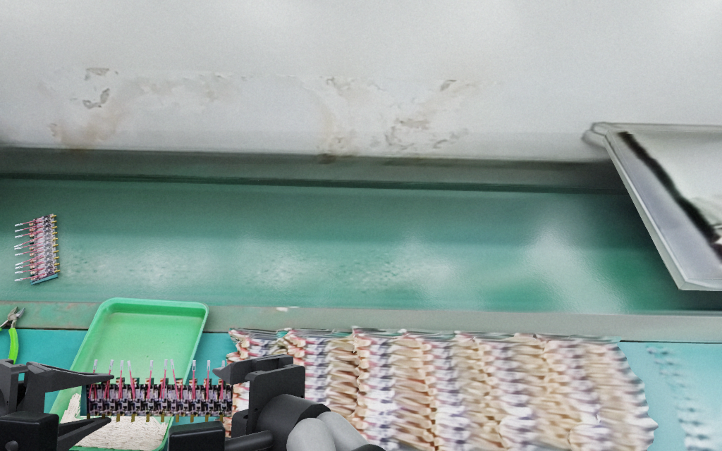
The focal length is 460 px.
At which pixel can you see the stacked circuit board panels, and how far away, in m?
[505,397], 0.615 m

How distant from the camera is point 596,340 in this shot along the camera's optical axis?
2.247 feet

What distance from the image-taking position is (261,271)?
2.640ft

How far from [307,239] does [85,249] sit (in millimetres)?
392

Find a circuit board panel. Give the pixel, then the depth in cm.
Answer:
(221, 398), 51.0 cm

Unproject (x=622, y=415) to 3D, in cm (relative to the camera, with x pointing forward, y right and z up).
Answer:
(60.6, 34.2, -24.8)

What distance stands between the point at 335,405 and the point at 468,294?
0.31m

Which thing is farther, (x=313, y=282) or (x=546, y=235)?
(x=546, y=235)

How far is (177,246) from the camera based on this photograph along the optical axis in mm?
838

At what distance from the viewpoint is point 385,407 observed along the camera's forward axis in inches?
23.47

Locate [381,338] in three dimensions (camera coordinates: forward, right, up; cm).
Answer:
(65.7, 2.8, -16.0)

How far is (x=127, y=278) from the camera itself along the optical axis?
2.579ft

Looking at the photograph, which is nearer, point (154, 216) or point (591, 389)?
point (591, 389)

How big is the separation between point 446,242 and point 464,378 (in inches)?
11.49

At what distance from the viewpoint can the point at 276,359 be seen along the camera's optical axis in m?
0.47

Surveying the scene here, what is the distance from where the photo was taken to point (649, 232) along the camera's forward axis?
2.629ft

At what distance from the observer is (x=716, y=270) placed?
712 millimetres

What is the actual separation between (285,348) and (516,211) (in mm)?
538

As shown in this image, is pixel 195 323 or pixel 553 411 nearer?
pixel 553 411
